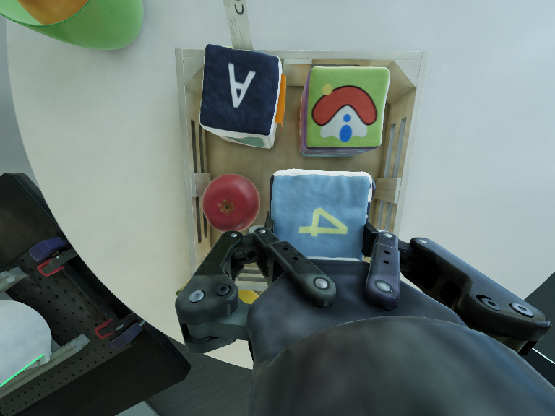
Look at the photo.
Input: So how far away from us is the colourful cube at column 347, row 125 in this picture?
Output: Close to 17.6 cm.
Input: What's the depth to pixel column 341, row 283?
Output: Close to 8.1 cm.
Input: Give the depth of the red apple at column 229, row 212 relative to the camera.
Output: That's 20.8 cm.
